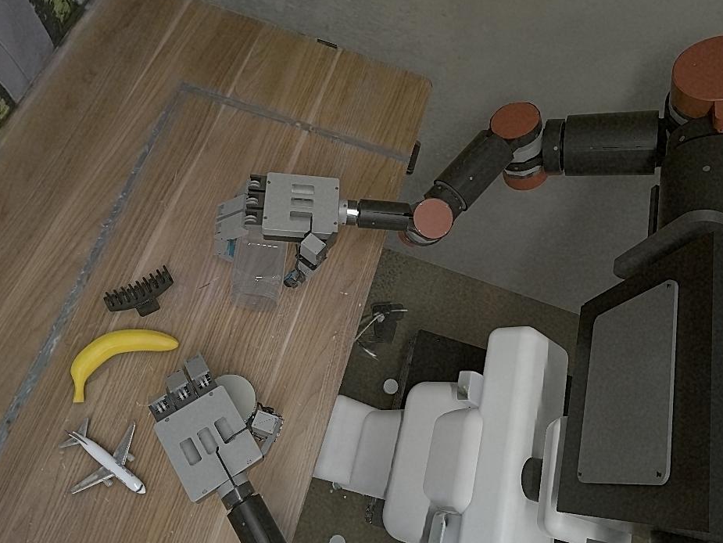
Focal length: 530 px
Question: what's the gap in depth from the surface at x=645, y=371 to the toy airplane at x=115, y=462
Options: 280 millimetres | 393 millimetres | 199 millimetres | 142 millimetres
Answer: 199 millimetres

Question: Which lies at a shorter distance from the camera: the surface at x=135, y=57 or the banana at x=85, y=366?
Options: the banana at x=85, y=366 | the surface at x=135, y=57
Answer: the banana at x=85, y=366

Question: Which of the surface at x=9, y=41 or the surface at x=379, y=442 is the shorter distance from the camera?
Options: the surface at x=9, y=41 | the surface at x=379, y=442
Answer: the surface at x=9, y=41

